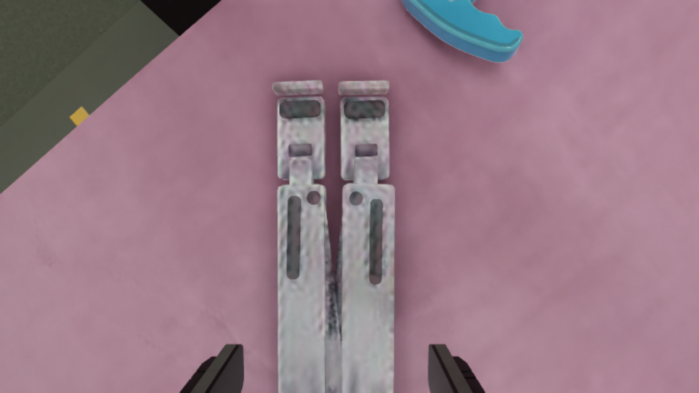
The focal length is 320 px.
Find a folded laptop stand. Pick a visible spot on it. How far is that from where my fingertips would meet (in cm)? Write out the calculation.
Where the fingertips would meet: pixel (336, 355), depth ≈ 15.2 cm
Folded laptop stand: pixel (317, 335), depth ≈ 17.7 cm
Forward = object depth - fingertip depth = 17.7 - 15.2 = 2.5 cm
Right of the fingertips ≈ -1.2 cm
Down from the fingertips ≈ 0.1 cm
Distance = sqrt(forward^2 + right^2 + down^2) = sqrt(2.5^2 + (-1.2)^2 + 0.1^2) = 2.8 cm
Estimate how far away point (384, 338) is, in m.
0.177
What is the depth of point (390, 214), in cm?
17.6
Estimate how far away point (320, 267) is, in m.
0.177
